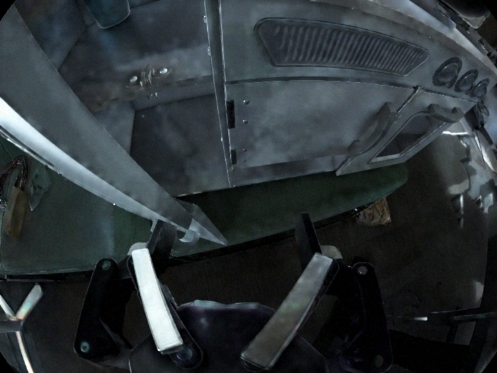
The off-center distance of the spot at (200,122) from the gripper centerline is 4.3 inches to the left.
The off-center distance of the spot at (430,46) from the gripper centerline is 7.9 inches to the right.
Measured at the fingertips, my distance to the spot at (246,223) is 12.0 inches.
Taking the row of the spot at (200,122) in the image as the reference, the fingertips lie below it.
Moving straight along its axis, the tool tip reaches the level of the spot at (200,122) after 14.8 inches.
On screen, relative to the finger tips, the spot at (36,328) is lower.
